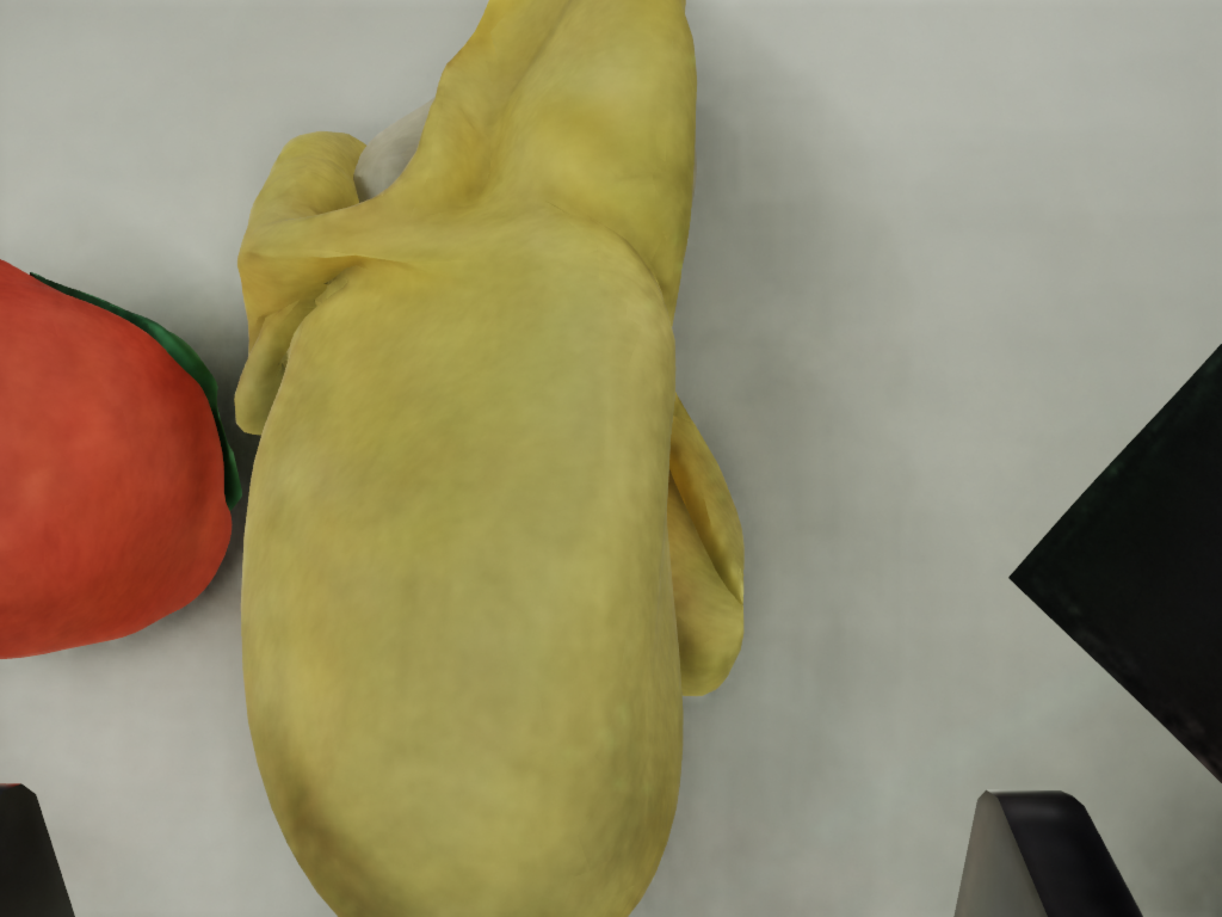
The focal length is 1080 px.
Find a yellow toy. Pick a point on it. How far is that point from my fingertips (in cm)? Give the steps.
Where the fingertips would meet: at (517, 794), depth: about 9.2 cm
Yellow toy: at (471, 270), depth: about 11.5 cm
Ahead = object depth - fingertip depth = 11.5 - 9.2 = 2.3 cm
Right of the fingertips: about -0.7 cm
Down from the fingertips: about -4.9 cm
Total distance = sqrt(ahead^2 + right^2 + down^2) = sqrt(2.3^2 + (-0.7)^2 + (-4.9)^2) = 5.5 cm
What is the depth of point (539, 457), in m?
0.10
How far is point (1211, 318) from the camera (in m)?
0.18
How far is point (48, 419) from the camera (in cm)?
12.7
